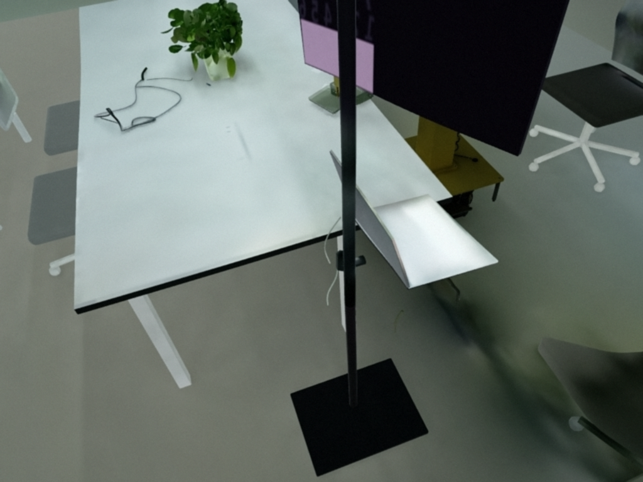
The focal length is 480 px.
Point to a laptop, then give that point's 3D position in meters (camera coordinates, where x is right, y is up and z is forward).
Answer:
(421, 235), at (0.272, 0.015, 1.320)

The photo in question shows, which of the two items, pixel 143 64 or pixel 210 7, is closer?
pixel 210 7

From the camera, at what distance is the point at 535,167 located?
2.75 metres

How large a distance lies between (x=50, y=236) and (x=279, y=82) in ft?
3.90

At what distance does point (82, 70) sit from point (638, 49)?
2.85 metres

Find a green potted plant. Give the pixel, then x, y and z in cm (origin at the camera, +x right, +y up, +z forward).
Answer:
(203,31), at (-50.1, 88.7, 204.4)

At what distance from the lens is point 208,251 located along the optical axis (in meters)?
1.48

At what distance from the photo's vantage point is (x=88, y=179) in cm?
176.9

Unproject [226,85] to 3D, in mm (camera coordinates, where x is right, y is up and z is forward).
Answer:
(-433, 710, 2195)

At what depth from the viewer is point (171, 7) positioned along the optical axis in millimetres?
2898

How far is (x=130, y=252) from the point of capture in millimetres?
1498

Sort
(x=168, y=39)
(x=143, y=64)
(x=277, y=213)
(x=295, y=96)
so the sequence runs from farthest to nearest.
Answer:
1. (x=168, y=39)
2. (x=143, y=64)
3. (x=295, y=96)
4. (x=277, y=213)

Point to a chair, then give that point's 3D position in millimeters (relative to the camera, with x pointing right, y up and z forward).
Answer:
(574, 90), at (1322, 785, 2517)

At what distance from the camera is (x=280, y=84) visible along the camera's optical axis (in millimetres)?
2168

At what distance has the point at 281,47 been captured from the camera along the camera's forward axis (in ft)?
7.96

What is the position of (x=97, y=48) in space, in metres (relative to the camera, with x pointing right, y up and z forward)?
(-1.186, 1.019, 2.555)

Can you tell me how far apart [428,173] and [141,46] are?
69.62 inches

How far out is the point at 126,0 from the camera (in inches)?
118.87

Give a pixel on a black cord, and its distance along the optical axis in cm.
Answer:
(118,122), 194.6 cm

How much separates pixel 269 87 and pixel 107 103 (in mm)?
723

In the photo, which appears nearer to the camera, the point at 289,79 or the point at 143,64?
the point at 289,79
